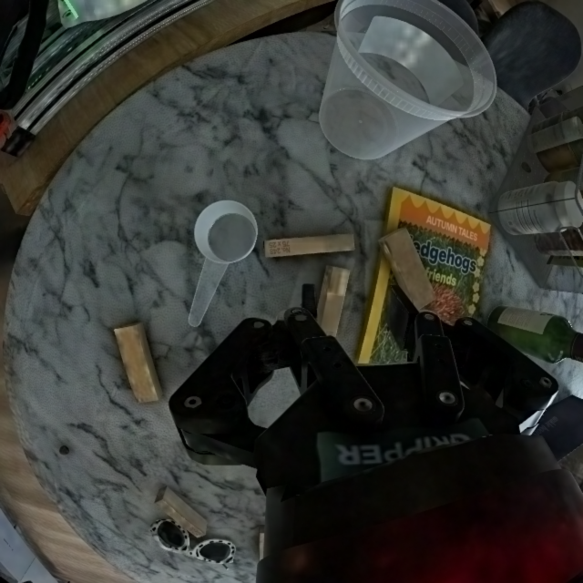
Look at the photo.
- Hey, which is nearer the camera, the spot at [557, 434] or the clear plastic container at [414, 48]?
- The clear plastic container at [414, 48].
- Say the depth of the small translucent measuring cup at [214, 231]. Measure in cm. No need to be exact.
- 25 centimeters.
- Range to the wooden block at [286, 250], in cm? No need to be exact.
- 23 centimeters.
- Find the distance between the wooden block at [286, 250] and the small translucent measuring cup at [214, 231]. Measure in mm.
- 68 millimeters.
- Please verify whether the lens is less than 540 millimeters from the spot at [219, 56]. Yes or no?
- Yes.
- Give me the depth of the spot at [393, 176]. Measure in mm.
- 264 millimeters.
